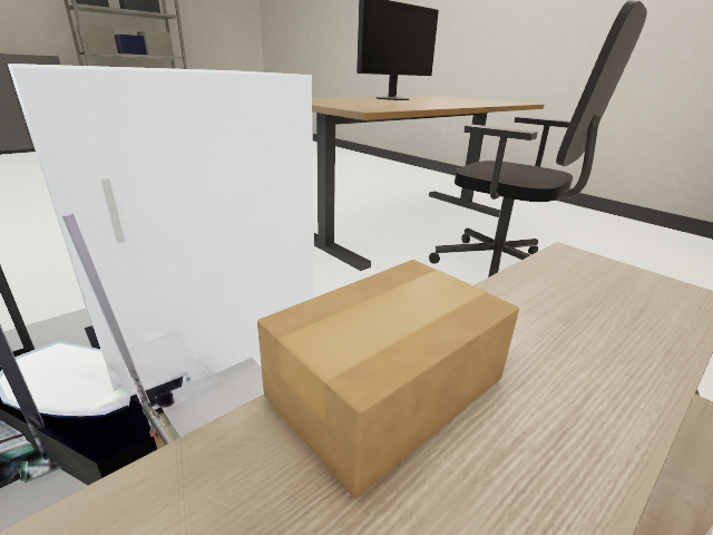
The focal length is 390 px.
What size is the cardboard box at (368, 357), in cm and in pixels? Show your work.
Real size ≈ 15.7 cm
Opposite edges: (288, 424), (462, 280)
Size in pixels = √((462 − 288)² + (424 − 280)²) = 226 px
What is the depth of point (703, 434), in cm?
42.3
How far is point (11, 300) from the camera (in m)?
1.216
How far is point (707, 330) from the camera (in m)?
0.368
